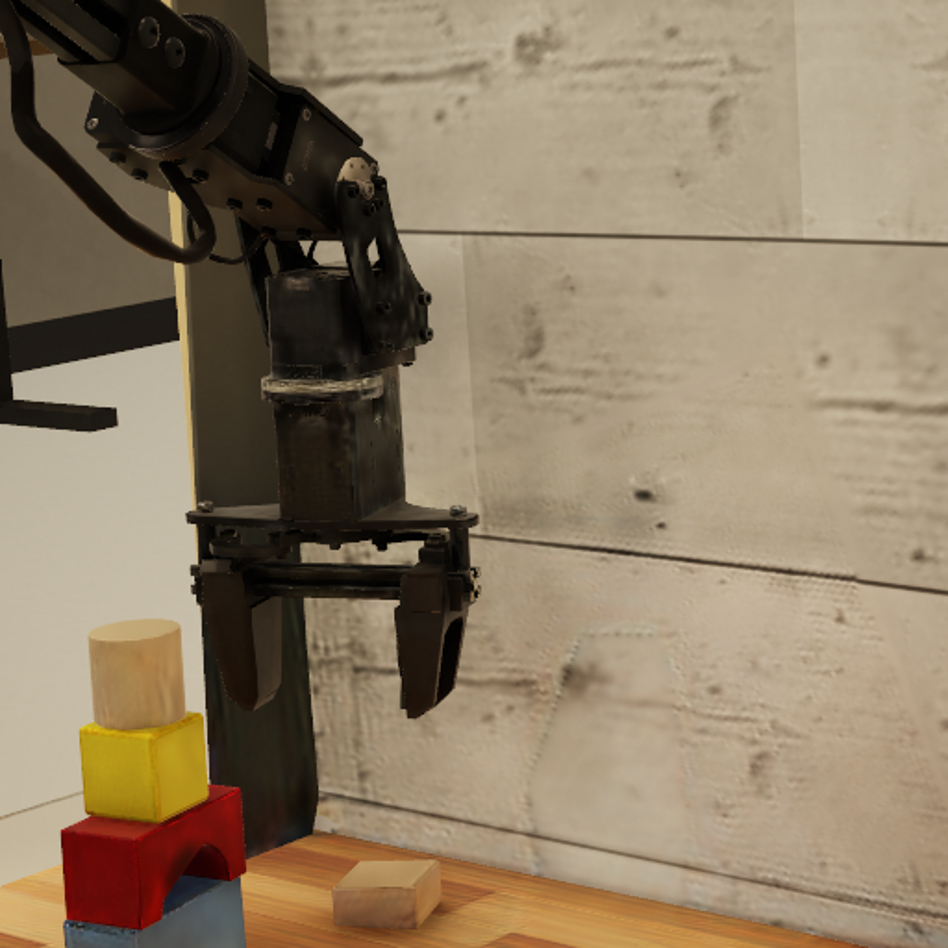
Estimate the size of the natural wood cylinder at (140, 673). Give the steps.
Physical size ≈ 2.9 cm
Endpoints: (91, 677), (183, 671)
Apparent size = √((183 − 91)² + (677 − 671)²) = 92 px
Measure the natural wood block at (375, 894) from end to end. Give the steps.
Physical size ≈ 3.9 cm
Endpoints: (331, 896), (440, 893)
Apparent size = √((440 − 331)² + (896 − 893)²) = 109 px
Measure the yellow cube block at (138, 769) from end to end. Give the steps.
Physical size ≈ 4.0 cm
Endpoints: (81, 774), (207, 765)
Apparent size = √((207 − 81)² + (774 − 765)²) = 126 px
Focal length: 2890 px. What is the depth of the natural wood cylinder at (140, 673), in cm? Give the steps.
Distance = focal length × physical size / apparent size = 2890 × 2.9 / 92 = 91.1 cm
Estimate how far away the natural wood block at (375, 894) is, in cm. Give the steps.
Distance = focal length × physical size / apparent size = 2890 × 3.9 / 109 = 103.4 cm
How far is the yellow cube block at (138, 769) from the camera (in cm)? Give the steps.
Distance = focal length × physical size / apparent size = 2890 × 4.0 / 126 = 91.7 cm
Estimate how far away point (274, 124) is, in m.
0.90
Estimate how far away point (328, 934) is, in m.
0.97
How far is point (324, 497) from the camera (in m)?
0.94
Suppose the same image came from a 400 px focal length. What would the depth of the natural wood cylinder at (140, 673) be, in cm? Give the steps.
Distance = focal length × physical size / apparent size = 400 × 2.9 / 92 = 12.6 cm
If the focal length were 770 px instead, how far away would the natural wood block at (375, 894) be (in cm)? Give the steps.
Distance = focal length × physical size / apparent size = 770 × 3.9 / 109 = 27.6 cm
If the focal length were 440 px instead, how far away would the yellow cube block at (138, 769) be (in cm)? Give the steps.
Distance = focal length × physical size / apparent size = 440 × 4.0 / 126 = 14.0 cm
